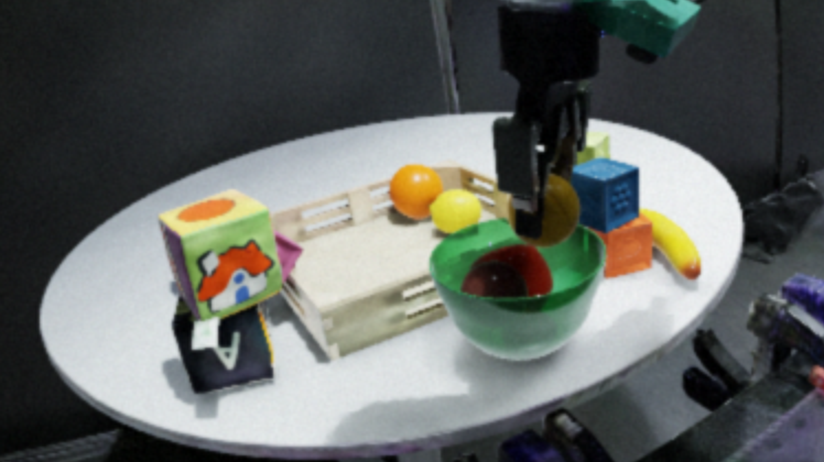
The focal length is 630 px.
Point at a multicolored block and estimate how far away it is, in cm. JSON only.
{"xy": [221, 251], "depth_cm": 48.8}
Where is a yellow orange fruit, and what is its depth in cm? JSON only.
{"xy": [562, 223], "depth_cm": 45.5}
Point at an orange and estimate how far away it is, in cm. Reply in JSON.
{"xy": [410, 203], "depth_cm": 78.7}
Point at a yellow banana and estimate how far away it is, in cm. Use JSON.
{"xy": [662, 236], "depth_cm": 59.1}
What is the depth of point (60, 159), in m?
1.366
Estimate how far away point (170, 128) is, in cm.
142.3
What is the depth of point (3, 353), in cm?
144.2
